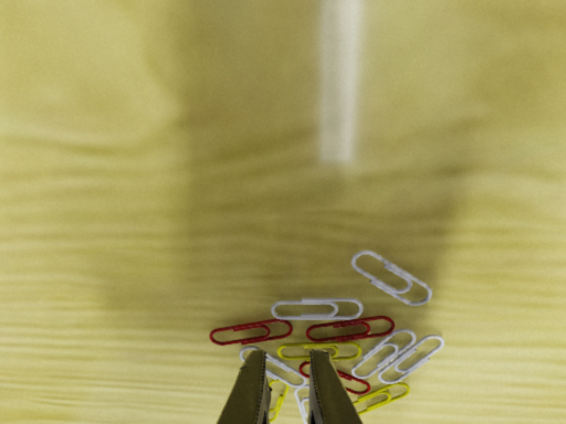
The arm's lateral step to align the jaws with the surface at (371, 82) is 1.8 cm right.
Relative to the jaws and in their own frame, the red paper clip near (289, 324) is 0.1 cm right, 0.1 cm up and 1.5 cm forward.
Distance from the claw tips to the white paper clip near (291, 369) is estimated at 2.6 cm.
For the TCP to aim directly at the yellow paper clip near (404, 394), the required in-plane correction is 4.3 cm right and 3.4 cm down.
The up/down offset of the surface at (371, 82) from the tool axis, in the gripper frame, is 7.4 cm up.
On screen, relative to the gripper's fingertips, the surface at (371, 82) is higher.
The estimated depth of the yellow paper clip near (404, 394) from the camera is 12.6 cm.
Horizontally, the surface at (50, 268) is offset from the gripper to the left.
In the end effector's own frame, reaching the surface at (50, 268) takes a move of 7.3 cm left, 1.9 cm up and 2.0 cm forward.
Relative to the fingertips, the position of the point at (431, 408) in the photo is lower.
